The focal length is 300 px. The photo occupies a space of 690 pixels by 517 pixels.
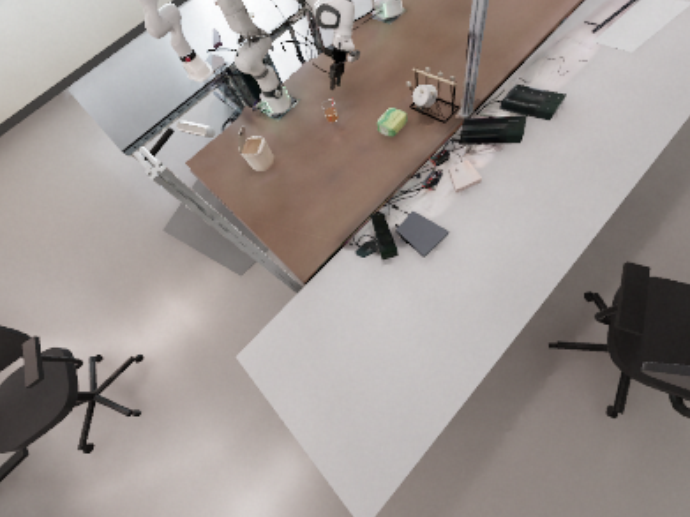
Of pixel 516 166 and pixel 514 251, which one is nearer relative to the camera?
pixel 514 251

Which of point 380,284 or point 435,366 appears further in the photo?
point 380,284

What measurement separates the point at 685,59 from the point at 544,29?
65.0 centimetres

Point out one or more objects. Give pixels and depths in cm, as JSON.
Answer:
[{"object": "white paper", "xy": [636, 30], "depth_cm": 144.0}, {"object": "white carton", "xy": [461, 179], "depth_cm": 129.8}, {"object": "cream bin", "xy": [260, 154], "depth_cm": 154.7}, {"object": "small computer", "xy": [415, 226], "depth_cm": 126.0}, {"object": "big adapter", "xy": [387, 242], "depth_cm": 123.0}]

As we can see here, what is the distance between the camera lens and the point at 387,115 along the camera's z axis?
1.529 metres

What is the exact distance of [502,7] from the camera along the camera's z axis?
175.4 centimetres

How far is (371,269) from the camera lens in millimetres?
1257

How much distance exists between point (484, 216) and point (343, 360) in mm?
832

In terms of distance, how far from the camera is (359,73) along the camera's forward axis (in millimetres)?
1812

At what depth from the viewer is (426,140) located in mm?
1475

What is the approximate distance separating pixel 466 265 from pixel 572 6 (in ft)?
5.574

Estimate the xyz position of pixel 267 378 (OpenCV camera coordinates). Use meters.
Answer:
(-0.303, 0.473, 1.173)

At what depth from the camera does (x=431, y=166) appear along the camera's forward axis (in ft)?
4.590

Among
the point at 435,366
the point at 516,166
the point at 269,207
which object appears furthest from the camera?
the point at 269,207

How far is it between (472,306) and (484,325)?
0.264 ft

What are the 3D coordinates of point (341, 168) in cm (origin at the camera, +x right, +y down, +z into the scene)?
(-1.6, -46.5, 153.0)

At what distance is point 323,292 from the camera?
126.7 centimetres

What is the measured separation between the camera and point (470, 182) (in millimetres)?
1280
